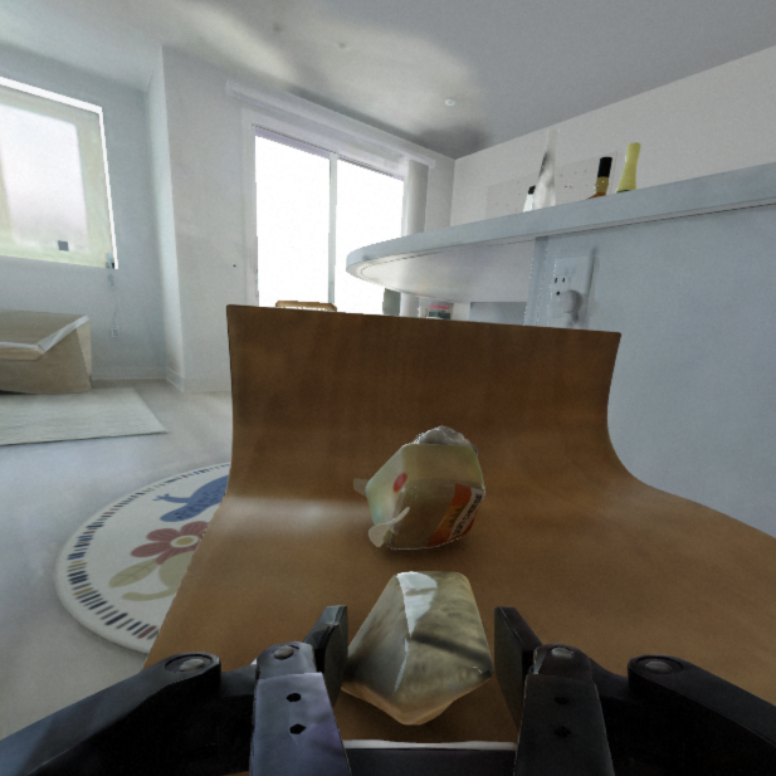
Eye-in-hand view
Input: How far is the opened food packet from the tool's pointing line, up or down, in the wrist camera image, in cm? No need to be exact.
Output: up by 3 centimetres
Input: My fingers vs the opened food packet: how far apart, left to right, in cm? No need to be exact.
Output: right by 1 centimetre
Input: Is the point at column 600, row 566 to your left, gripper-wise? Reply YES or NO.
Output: NO
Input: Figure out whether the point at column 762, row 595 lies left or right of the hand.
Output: right
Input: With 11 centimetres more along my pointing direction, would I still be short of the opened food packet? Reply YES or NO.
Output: NO
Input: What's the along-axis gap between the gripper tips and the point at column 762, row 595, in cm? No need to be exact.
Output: 7 centimetres
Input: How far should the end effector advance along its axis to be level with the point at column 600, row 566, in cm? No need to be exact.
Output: 9 centimetres
